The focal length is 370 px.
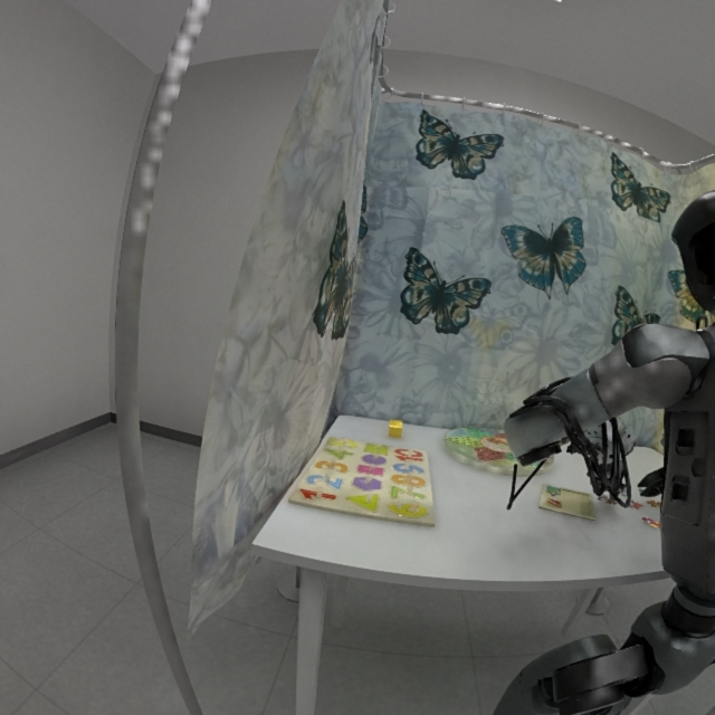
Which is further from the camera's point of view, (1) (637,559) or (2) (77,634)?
(2) (77,634)

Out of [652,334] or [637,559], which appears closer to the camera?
[652,334]

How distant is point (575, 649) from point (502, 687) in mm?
801

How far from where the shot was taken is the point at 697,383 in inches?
10.28

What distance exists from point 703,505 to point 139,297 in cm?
56.6

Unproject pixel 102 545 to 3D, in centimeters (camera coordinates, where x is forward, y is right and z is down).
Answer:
(112.5, -106.5, 78.5)

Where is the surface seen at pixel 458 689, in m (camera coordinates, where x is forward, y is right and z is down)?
(0.746, 0.303, 0.996)

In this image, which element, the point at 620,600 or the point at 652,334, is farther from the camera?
the point at 620,600

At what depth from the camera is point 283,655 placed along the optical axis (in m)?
0.853

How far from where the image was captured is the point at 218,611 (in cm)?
98.3

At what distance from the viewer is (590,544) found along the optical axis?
0.427m

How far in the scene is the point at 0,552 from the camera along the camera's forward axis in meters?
0.813

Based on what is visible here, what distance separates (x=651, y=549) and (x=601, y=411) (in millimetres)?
324

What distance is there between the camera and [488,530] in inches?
19.01

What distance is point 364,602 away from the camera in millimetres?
1146

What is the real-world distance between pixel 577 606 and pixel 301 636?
3.462 feet

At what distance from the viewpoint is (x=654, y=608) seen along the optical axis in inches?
10.96
